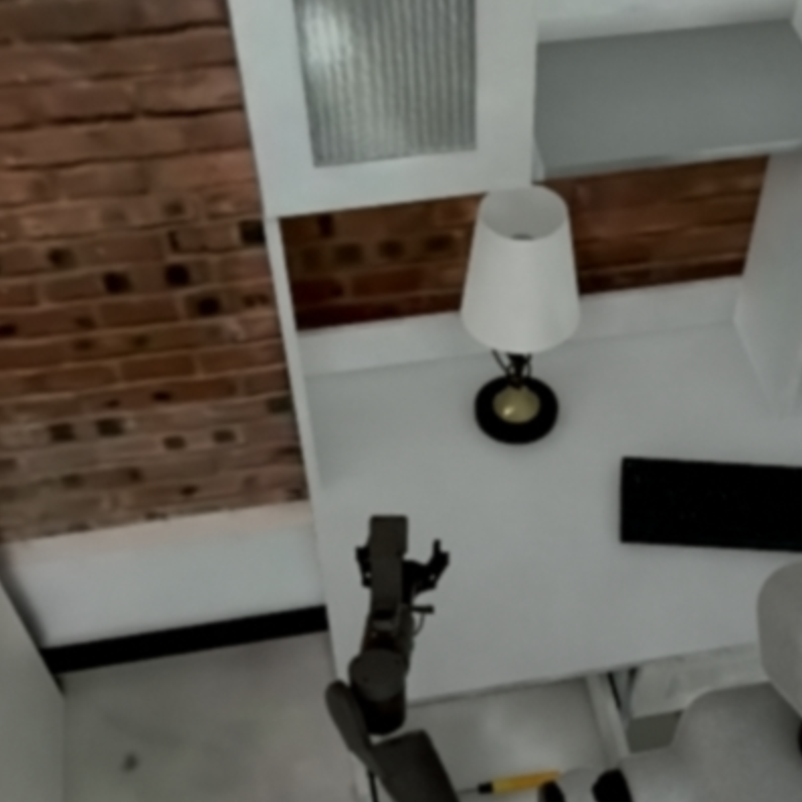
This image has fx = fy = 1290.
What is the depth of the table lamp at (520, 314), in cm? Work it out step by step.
Physical span ≈ 16.0 cm
Edges: (462, 322), (579, 308)
Span in the image = sqrt((579 - 462)^2 + (322 - 308)^2) = 118 px
Distance from the camera = focal length * physical span / span in the image = 1290 * 16.0 / 118 = 174.9 cm
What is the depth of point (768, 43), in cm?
162.9
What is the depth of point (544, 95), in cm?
155.7
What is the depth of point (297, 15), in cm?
124.5
